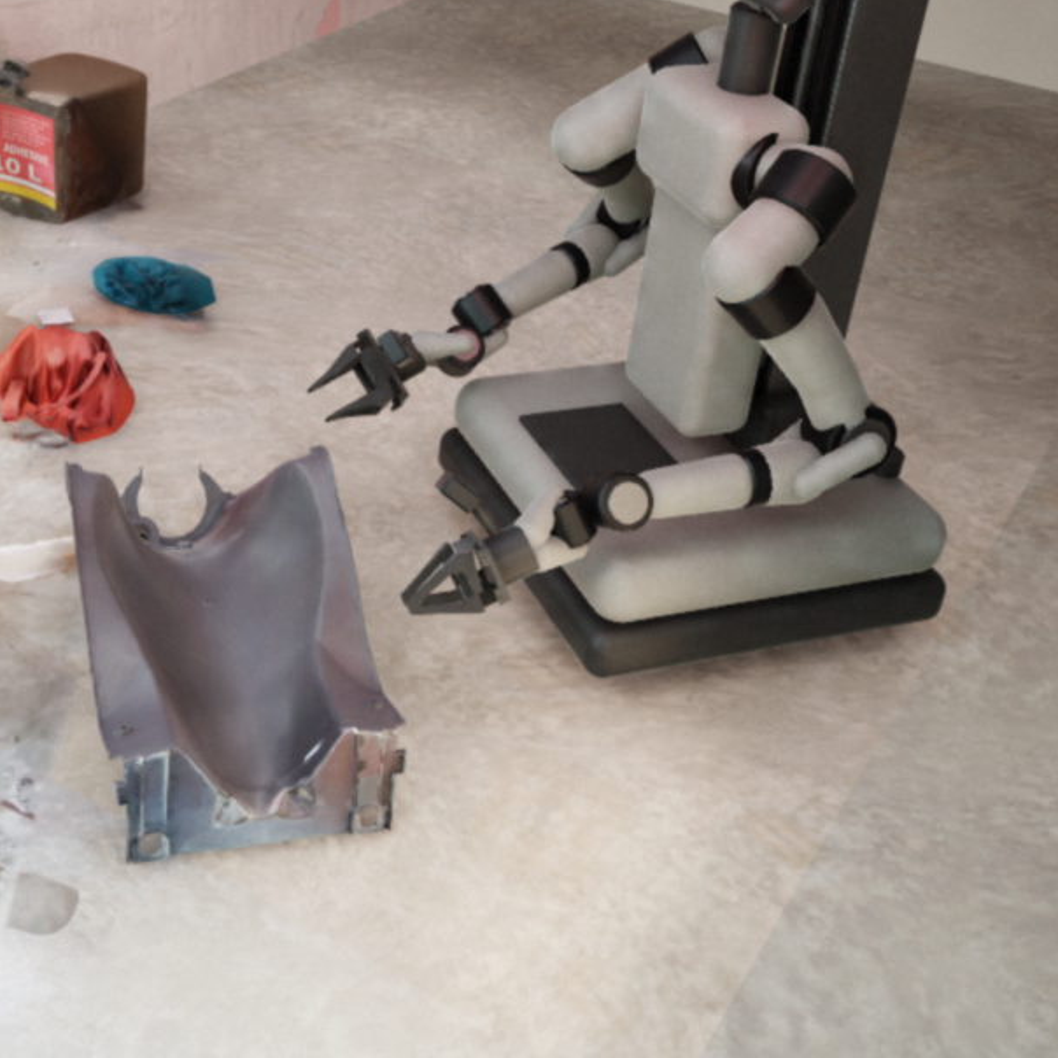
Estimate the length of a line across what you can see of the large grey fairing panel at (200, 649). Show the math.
Real span ≈ 30.6 cm
Edge pixels: (89, 664), (366, 628)
Apparent span = √((366 - 89)² + (664 - 628)²) = 279 px
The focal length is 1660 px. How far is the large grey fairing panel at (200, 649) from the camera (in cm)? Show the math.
Depth = focal length · real span / apparent span = 1660 · 30.6 / 279 = 182.1 cm
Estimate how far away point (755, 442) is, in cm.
204.1
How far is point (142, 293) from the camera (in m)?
2.715
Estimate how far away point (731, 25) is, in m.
1.815
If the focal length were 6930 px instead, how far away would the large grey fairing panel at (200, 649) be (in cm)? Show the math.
Depth = focal length · real span / apparent span = 6930 · 30.6 / 279 = 760.1 cm
